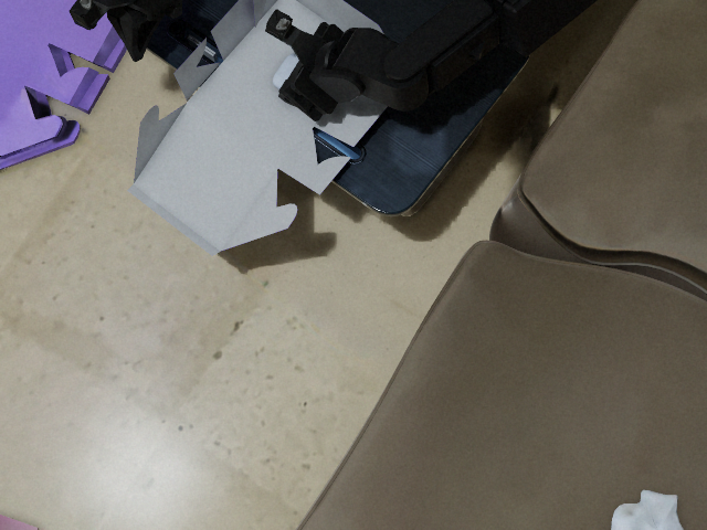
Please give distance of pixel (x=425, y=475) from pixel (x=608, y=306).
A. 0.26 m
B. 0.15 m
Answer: A
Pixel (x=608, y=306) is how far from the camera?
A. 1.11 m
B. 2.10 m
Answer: A
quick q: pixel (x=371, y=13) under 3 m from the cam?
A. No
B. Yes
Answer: B
